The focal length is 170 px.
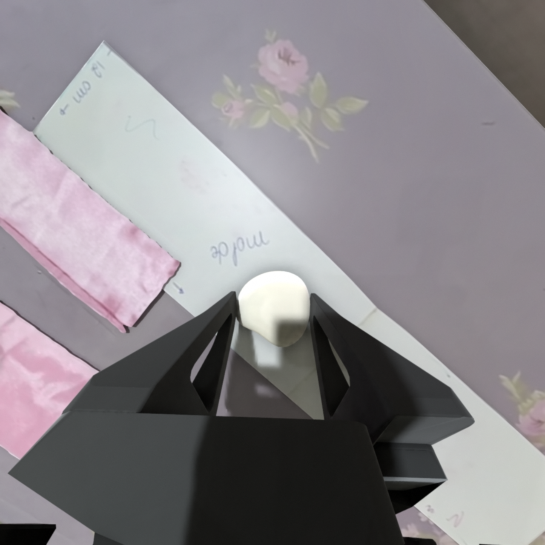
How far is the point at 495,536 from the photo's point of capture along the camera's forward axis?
0.492 ft

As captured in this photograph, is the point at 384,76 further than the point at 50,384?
No

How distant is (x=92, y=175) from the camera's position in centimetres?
12.8

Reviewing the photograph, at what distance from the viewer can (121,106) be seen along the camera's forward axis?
0.12 metres

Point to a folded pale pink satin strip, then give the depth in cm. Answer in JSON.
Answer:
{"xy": [78, 220], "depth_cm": 12.9}

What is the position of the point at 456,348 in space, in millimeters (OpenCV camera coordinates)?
(149, 61, 138)

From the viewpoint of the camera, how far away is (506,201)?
0.13m

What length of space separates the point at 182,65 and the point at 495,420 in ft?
1.21

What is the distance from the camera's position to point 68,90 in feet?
0.40

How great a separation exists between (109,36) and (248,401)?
11.63 inches

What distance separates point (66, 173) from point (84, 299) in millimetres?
95

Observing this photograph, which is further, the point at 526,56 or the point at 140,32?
the point at 526,56

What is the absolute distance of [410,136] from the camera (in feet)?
0.41

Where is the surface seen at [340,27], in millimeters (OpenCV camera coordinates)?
(48, -172, 119)

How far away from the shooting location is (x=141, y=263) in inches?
5.16

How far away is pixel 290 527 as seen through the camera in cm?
2.7

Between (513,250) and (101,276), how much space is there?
318mm
